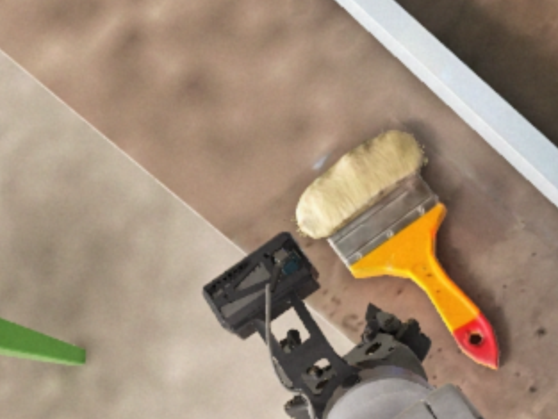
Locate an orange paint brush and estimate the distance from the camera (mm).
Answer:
(378,221), 1111 mm

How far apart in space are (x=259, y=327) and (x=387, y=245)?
321mm

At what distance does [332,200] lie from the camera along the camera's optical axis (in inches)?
44.07

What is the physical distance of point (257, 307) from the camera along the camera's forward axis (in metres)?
0.805

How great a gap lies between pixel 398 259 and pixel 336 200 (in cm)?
7.5

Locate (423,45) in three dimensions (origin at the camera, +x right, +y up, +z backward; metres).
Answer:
(0.124, 0.141, -1.122)

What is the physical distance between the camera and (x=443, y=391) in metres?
0.687

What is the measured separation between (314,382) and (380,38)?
0.429 metres

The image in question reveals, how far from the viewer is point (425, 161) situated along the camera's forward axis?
113.2 centimetres

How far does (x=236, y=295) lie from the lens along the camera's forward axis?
808 millimetres

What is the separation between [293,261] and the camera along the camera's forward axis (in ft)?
2.598

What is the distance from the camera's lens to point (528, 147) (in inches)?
41.66

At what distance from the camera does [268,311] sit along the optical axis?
2.548ft

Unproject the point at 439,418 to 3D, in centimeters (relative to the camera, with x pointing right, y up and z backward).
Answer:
(8.3, -10.8, -67.2)
